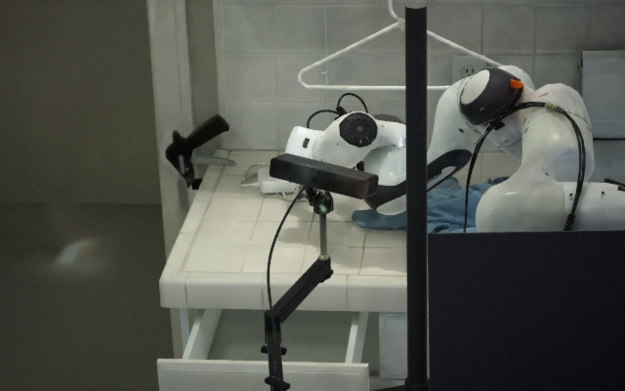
the black clamp seen at <178, 159> depth estimate	3.49 m
Euclidean the black clamp seen at <178, 159>–the white clothing hanger seen at <396, 25>	0.65 m
the spot at pixel <569, 344> z distance from camera	2.19 m
closest between the spot at pixel <235, 154> and the spot at pixel <164, 332>	The spot at pixel <235, 154>
